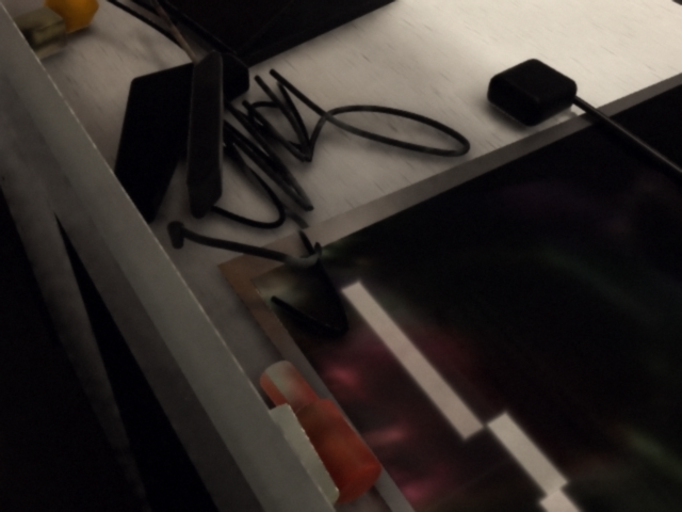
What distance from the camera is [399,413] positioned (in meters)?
0.415

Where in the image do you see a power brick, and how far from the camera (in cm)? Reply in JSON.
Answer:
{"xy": [184, 105], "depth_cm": 57.4}

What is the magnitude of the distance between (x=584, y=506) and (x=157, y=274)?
9.57 inches

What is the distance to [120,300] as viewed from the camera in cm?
39.5

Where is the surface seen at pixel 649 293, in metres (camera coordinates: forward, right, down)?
(0.483, 0.199, 0.024)

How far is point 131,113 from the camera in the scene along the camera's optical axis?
564mm

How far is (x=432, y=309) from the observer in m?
0.467

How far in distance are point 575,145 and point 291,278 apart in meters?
0.262

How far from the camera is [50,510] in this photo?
1266mm

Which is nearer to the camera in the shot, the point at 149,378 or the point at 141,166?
the point at 149,378

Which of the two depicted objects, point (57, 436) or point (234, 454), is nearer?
point (234, 454)

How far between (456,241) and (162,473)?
0.571 meters

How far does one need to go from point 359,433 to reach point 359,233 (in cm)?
15.4

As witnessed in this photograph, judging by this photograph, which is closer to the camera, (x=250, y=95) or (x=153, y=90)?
(x=153, y=90)

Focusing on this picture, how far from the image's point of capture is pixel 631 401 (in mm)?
426

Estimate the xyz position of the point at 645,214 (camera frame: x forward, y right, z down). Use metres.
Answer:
(0.536, 0.218, -0.029)

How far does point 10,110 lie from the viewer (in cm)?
52.1

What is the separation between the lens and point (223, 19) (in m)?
0.656
